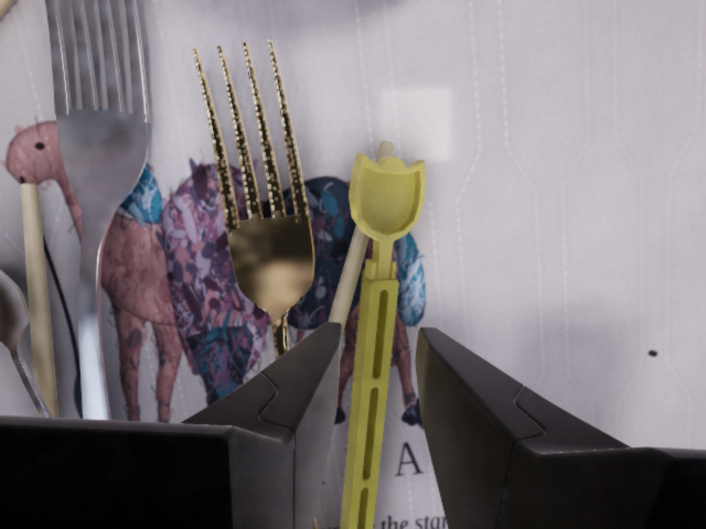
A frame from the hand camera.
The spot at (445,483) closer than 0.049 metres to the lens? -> No.
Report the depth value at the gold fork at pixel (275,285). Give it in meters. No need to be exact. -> 0.13
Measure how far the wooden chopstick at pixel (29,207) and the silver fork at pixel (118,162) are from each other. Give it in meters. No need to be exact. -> 0.03
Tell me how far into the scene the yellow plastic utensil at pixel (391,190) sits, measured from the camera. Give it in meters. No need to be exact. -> 0.13
